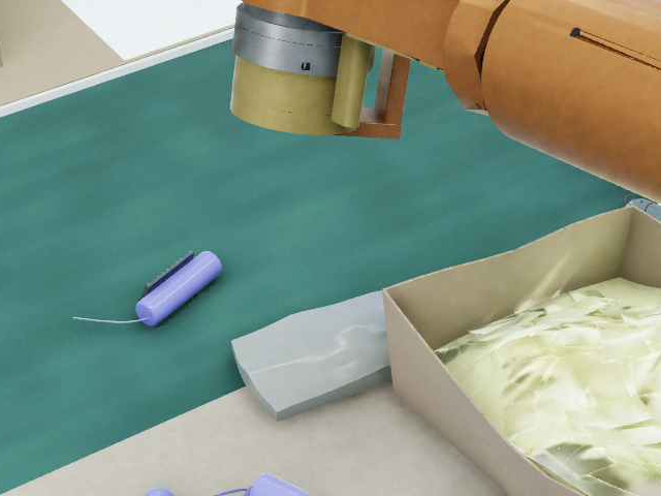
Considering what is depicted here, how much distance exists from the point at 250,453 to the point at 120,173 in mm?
311

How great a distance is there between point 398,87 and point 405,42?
0.277 feet

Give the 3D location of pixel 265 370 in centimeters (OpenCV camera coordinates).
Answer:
(-3.8, 7.3, 99.7)

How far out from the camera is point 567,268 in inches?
40.03

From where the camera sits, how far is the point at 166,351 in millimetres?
1047

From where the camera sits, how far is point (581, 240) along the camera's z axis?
100.8 centimetres

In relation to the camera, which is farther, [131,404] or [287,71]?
[131,404]

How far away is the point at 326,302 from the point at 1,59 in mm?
385

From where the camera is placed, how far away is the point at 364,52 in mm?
713

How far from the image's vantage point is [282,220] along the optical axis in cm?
115.2

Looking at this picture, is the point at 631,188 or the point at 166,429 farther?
the point at 166,429

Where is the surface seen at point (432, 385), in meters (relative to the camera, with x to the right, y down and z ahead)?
(0.057, 0.077, 0.943)

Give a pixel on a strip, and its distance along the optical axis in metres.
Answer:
(610,411), 0.879 metres

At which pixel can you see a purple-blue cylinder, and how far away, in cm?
[163,301], 106.0 cm

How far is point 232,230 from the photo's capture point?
114.4cm

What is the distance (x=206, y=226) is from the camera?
114.9 cm

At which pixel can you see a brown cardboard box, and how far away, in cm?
(570, 253), 101.0 cm

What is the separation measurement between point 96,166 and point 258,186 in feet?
0.398

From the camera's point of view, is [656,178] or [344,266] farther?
[344,266]

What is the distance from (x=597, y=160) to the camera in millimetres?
576

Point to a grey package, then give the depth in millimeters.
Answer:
(273,369), 997 millimeters
